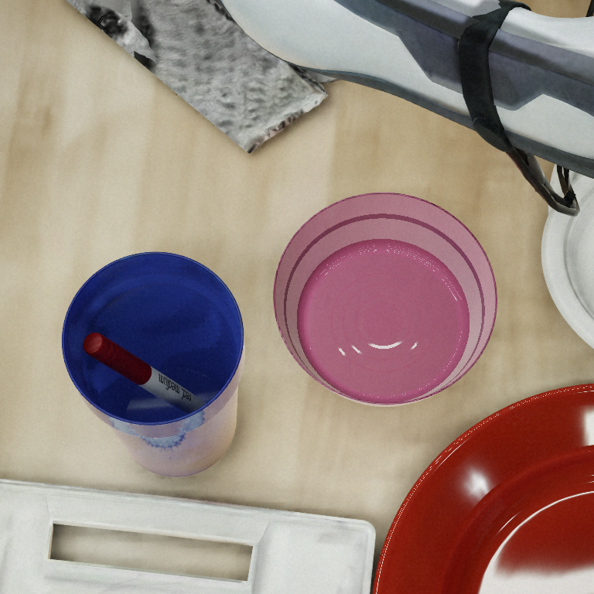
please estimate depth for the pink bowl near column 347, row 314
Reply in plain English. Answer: I'd say 48 inches.
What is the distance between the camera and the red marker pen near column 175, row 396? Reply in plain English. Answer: Approximately 45 inches.
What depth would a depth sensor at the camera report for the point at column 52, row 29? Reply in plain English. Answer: Maybe 50 inches.
